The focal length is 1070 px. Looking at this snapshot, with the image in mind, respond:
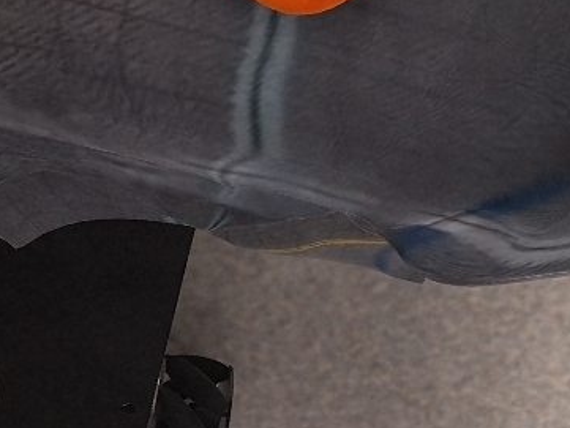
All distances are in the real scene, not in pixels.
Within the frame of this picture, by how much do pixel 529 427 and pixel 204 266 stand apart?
1.332 feet

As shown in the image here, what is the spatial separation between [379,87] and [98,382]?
0.53 meters

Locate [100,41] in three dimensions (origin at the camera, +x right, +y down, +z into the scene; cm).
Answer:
(-4.9, -4.5, 28.5)

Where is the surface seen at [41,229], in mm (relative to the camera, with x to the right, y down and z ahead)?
(-106, 7, 474)

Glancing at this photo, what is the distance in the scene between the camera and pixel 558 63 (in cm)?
29.0

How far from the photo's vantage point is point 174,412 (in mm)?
963

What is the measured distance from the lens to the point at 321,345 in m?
1.10

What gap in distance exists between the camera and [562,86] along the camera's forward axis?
0.29 metres

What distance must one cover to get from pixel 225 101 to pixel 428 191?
0.208ft

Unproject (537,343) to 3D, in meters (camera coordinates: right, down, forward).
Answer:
(0.262, 0.134, 1.108)

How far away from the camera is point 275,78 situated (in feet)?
0.97

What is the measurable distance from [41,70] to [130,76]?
23mm

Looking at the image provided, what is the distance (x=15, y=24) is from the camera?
28.1cm

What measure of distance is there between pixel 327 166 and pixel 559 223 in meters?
0.07

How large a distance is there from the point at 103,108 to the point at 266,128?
0.148ft

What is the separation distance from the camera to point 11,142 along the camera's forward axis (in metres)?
0.30

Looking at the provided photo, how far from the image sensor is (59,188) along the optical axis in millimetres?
446

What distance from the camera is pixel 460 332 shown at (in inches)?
43.27
